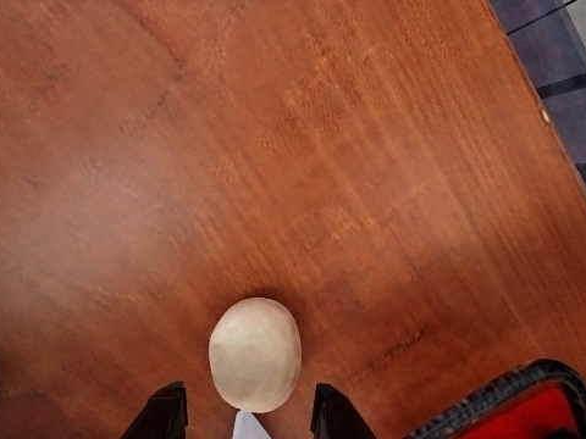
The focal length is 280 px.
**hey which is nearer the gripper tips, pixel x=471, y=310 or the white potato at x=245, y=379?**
the white potato at x=245, y=379

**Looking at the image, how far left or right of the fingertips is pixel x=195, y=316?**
33 millimetres left

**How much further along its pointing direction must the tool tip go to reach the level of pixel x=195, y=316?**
43 millimetres

